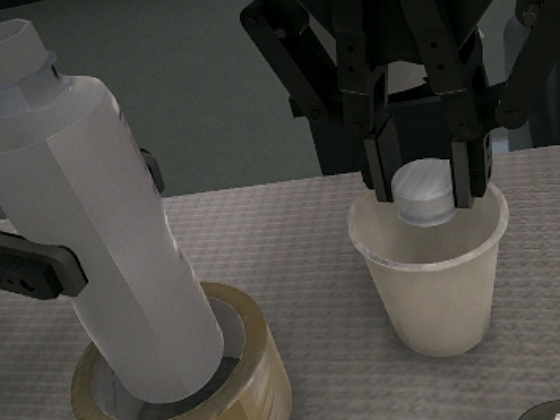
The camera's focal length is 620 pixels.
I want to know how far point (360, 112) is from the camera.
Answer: ~10 inches
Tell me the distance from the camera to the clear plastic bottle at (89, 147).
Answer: ~9 inches
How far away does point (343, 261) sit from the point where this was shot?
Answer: ~16 inches
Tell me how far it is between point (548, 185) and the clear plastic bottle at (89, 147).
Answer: ~12 inches
